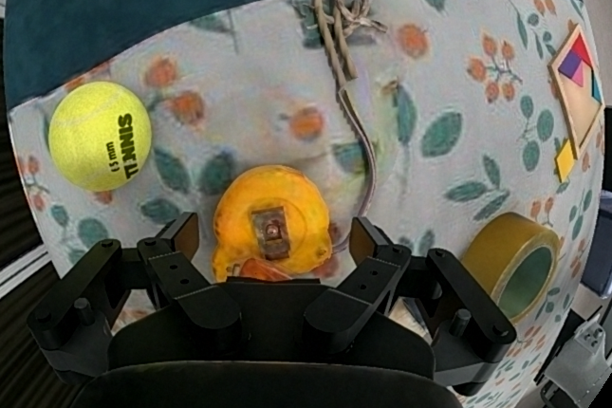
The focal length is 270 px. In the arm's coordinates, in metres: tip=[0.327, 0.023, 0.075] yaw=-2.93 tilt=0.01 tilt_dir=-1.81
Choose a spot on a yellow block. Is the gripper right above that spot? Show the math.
Yellow block: pixel (563, 160)
Going straight down, the gripper lands at: (274, 208)
Offset right in the image ~ 0.306 m
Offset up in the image ~ 0.047 m
Image right, in the arm's axes = (cos(yaw), sin(yaw)) = (cos(-2.93), sin(-2.93)) = (-0.978, -0.210)
Image up, in the arm's axes = (-sin(yaw), cos(yaw)) = (0.210, -0.978)
Move = offset right * image right + offset up * image up = 0.306 * (-0.978, -0.210) + 0.047 * (0.210, -0.978) = (-0.289, -0.110) m
Target = tip + move = (0.327, 0.023) + (-0.289, -0.110) = (0.038, -0.087) m
Length of the move = sqrt((-0.289)**2 + (-0.110)**2) = 0.309 m
Lined up (within 0.02 m)? 0.309 >= 0.02, so no
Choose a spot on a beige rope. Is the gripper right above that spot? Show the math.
Beige rope: pixel (333, 58)
Going straight down, the gripper lands at: (274, 208)
Offset right in the image ~ 0.034 m
Offset up in the image ~ 0.101 m
Image right, in the arm's axes = (cos(yaw), sin(yaw)) = (cos(-2.93), sin(-2.93)) = (-0.978, -0.210)
Image up, in the arm's axes = (-sin(yaw), cos(yaw)) = (0.210, -0.978)
Move = offset right * image right + offset up * image up = 0.034 * (-0.978, -0.210) + 0.101 * (0.210, -0.978) = (-0.012, -0.106) m
Target = tip + move = (0.327, 0.023) + (-0.012, -0.106) = (0.315, -0.083) m
Length of the move = sqrt((-0.012)**2 + (-0.106)**2) = 0.107 m
Lined up (within 0.02 m)? 0.107 >= 0.02, so no
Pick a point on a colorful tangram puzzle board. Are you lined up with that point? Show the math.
Colorful tangram puzzle board: pixel (562, 83)
Going straight down, the gripper lands at: (274, 208)
Offset right in the image ~ 0.288 m
Offset up in the image ~ 0.126 m
Image right, in the arm's axes = (cos(yaw), sin(yaw)) = (cos(-2.93), sin(-2.93)) = (-0.978, -0.210)
Image up, in the arm's axes = (-sin(yaw), cos(yaw)) = (0.210, -0.978)
Move = offset right * image right + offset up * image up = 0.288 * (-0.978, -0.210) + 0.126 * (0.210, -0.978) = (-0.255, -0.184) m
Target = tip + move = (0.327, 0.023) + (-0.255, -0.184) = (0.072, -0.161) m
Length of the move = sqrt((-0.255)**2 + (-0.184)**2) = 0.314 m
Lined up (within 0.02 m)? 0.314 >= 0.02, so no
